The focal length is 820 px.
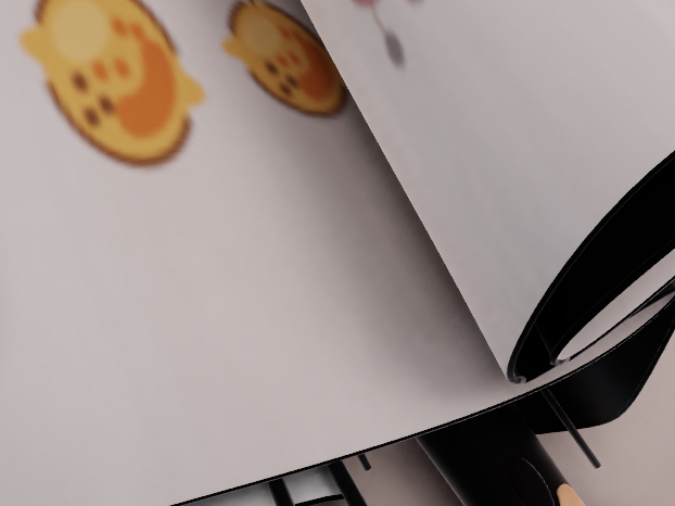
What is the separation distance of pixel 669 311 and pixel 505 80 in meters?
0.102

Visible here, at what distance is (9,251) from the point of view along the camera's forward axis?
119mm

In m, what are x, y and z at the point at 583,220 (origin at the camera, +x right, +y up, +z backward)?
(0.028, 0.004, -0.094)

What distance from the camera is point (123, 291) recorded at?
120 mm

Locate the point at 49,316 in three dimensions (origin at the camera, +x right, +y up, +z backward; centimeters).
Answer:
(-4.1, -0.9, -11.8)

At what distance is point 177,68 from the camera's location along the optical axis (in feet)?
0.422

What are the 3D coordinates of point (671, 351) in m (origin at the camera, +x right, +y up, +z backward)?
(0.122, -0.036, -0.304)

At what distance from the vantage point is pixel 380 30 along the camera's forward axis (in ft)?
0.358

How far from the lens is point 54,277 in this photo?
0.119 m

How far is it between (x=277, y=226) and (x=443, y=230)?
27 mm

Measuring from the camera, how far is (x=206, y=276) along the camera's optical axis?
0.122 metres

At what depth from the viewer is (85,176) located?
122mm

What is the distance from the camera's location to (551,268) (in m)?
0.099

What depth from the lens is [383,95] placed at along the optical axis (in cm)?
11.4

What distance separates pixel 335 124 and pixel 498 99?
0.046 m

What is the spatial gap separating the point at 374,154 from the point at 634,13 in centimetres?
5.8

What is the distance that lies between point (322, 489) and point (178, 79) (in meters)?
0.066
